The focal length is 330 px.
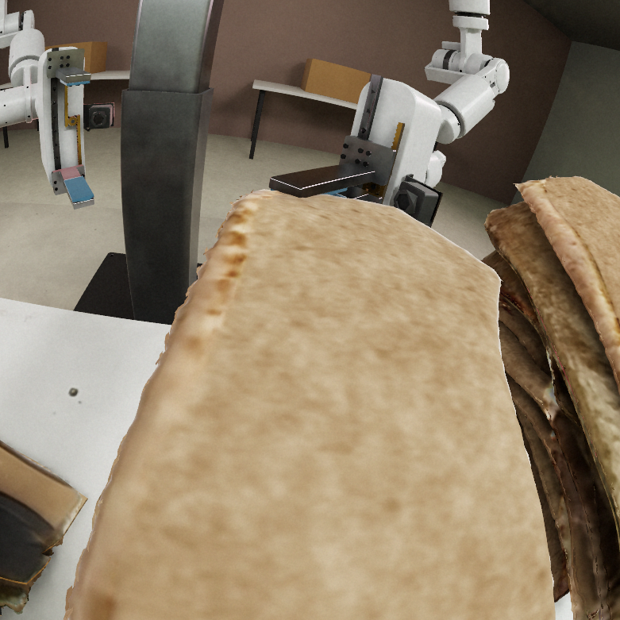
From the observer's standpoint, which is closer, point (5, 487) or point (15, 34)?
point (5, 487)

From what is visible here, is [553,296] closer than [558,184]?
Yes

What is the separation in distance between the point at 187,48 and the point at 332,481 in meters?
0.547

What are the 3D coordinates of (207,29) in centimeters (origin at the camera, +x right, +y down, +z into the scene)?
(-14.8, -41.8, 34.3)

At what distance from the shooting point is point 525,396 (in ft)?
0.706

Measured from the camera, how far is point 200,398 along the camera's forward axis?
0.210ft

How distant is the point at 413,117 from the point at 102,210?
200.0 centimetres

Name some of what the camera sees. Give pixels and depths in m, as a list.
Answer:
- brown angular panel (592, 223): 0.187 m

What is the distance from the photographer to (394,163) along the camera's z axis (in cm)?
21.1

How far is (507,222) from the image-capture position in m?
0.253

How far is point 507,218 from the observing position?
0.257 meters

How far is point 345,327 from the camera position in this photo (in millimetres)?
87

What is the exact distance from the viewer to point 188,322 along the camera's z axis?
0.082 meters

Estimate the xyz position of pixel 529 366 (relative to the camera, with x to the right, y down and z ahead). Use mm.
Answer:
(174, 48, 217)

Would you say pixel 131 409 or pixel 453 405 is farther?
pixel 131 409

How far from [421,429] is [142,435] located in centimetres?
5.8

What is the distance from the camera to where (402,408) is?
7.0 cm

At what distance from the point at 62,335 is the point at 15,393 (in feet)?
0.236
